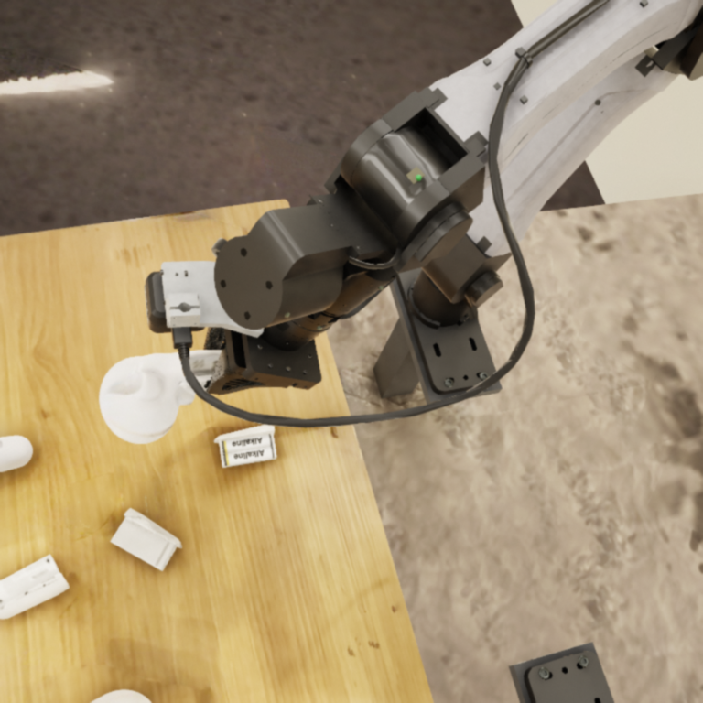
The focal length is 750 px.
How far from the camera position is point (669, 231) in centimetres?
119.3

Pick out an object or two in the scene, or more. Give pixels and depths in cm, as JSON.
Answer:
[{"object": "white battery pack", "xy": [264, 448], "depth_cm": 69.3}, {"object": "white controller", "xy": [143, 398], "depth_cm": 59.2}]

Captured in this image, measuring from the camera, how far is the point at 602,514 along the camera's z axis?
96.1cm

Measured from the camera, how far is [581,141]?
580 millimetres

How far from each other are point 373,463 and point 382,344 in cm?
16.5

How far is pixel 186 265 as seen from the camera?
540 millimetres

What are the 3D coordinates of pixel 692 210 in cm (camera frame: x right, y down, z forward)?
(55.3, -23.0, 122.3)

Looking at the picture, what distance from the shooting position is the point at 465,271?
657 mm

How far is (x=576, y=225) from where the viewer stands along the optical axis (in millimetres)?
1162

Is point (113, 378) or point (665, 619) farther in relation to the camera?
point (665, 619)

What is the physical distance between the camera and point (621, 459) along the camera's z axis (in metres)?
1.001

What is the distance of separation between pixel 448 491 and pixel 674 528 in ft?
0.999

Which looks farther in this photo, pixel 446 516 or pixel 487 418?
pixel 487 418

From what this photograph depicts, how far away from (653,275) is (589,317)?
145mm

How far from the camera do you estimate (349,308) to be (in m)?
0.526

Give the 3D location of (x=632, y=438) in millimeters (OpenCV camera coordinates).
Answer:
(380, 118, 1017)

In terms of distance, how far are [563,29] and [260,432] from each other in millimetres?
416

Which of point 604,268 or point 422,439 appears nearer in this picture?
point 422,439
